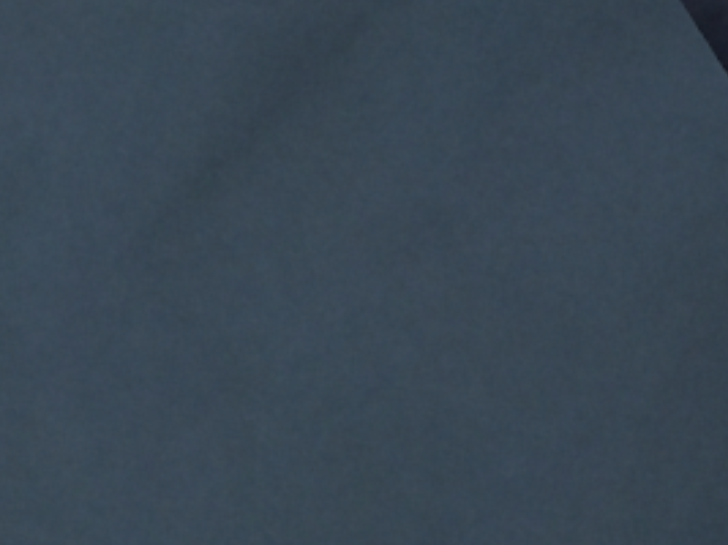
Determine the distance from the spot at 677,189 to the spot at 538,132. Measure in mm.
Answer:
14 millimetres
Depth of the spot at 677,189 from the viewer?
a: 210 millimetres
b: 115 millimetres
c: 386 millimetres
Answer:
c
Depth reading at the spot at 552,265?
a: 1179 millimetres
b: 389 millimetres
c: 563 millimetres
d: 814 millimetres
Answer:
b
